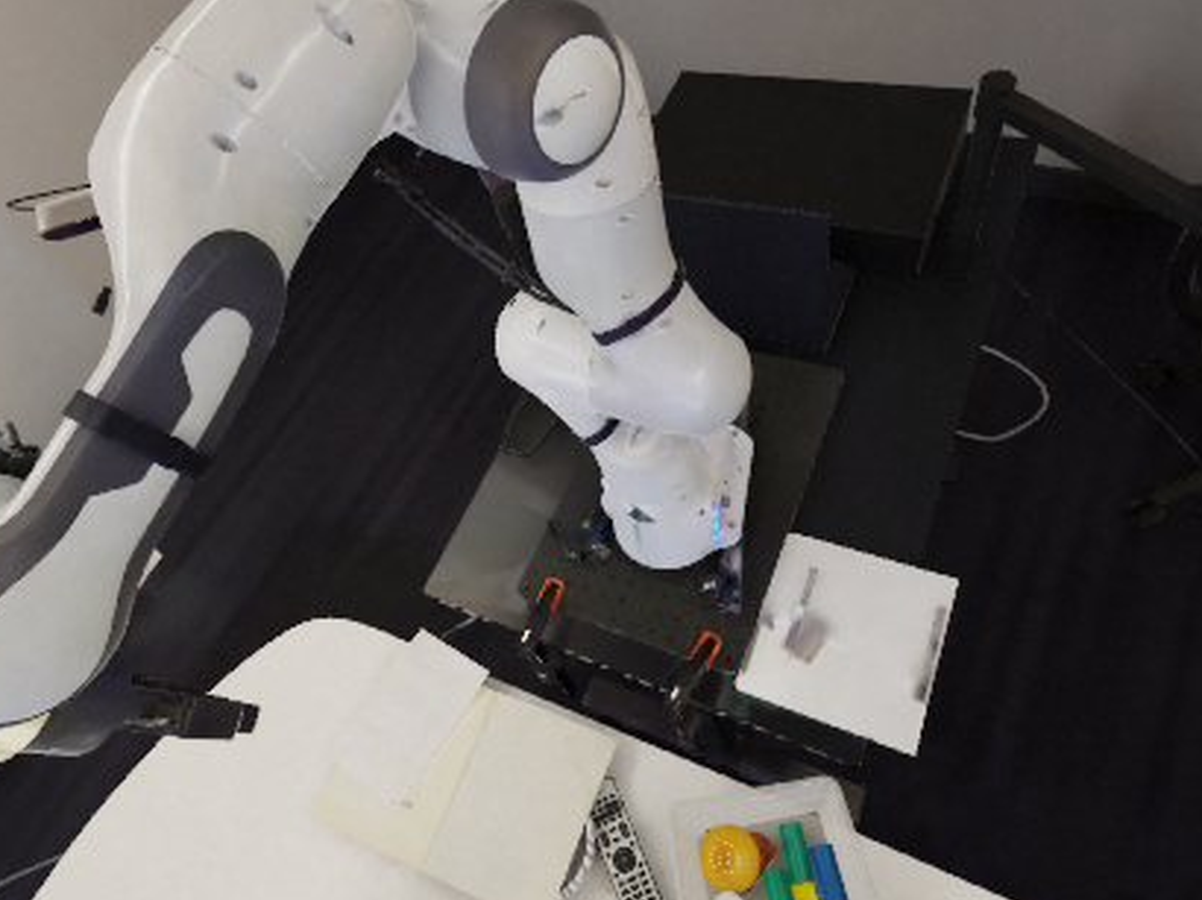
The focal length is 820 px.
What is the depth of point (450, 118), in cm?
46.8
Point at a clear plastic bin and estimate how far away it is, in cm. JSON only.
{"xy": [769, 807], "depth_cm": 97.7}
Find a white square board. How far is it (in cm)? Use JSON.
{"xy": [834, 622], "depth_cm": 97.6}
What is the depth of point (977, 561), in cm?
186.7
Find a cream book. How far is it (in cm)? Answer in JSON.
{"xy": [511, 766], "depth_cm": 109.0}
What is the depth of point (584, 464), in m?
1.167
